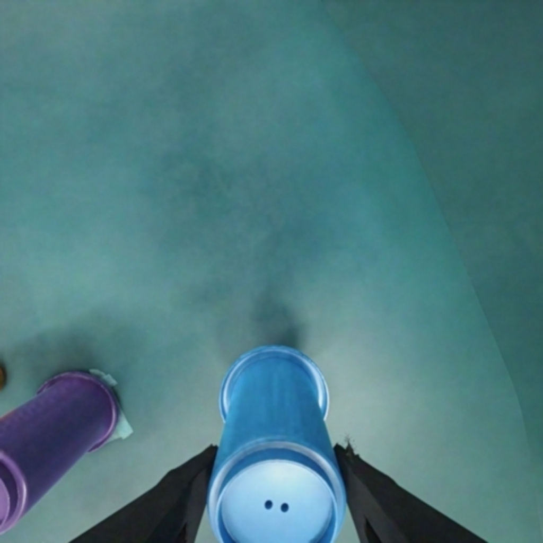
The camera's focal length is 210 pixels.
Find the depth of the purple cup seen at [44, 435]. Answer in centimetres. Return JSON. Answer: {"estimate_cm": 14.2}
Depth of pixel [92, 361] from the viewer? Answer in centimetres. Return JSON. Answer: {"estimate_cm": 19.1}
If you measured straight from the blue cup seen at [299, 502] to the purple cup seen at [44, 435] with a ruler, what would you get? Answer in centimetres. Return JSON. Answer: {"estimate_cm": 17.4}
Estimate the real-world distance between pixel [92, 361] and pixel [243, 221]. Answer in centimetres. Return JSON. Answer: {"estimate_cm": 18.4}
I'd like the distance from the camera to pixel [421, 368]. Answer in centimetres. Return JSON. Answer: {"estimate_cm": 19.2}
